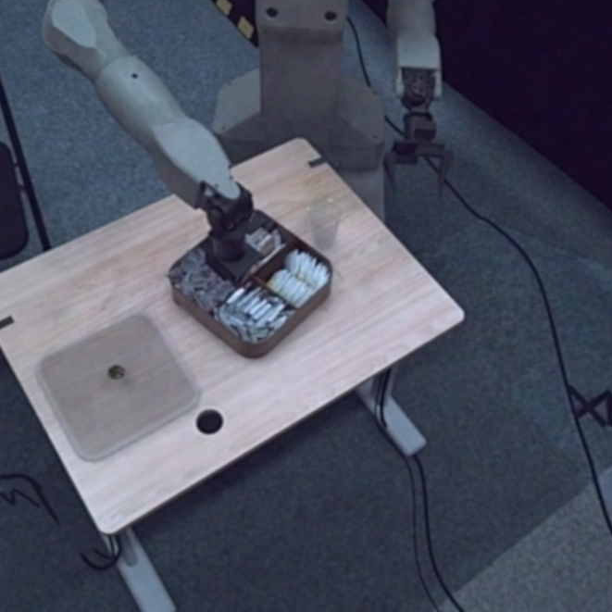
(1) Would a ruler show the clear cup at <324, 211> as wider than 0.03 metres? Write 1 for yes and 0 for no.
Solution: 1
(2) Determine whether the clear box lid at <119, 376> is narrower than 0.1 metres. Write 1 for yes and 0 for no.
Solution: 0
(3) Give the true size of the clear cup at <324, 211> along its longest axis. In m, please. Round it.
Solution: It measures roughly 0.1 metres.
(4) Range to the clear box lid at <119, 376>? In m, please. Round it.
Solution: Close to 1.5 metres.
